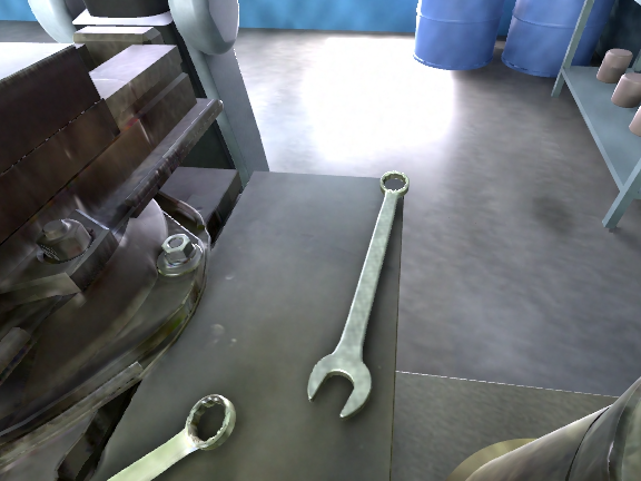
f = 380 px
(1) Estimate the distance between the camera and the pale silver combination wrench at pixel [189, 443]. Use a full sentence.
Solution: From where the picture was taken, the pale silver combination wrench at pixel [189, 443] is about 22.0 cm away.
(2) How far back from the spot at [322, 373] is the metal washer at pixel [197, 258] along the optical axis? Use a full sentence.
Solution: The range offset of the metal washer at pixel [197, 258] beyond the spot at [322, 373] is 6.3 cm.
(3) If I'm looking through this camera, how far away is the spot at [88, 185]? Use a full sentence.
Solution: From the viewpoint of this photo, the spot at [88, 185] is 29.8 cm away.
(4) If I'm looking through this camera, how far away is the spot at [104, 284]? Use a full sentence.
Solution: The spot at [104, 284] sits 26.6 cm from the camera.
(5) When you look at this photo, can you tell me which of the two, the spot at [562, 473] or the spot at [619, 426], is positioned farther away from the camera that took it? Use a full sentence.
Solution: In terms of distance to the camera, between the spot at [562, 473] and the spot at [619, 426] the larger belongs to the spot at [562, 473].
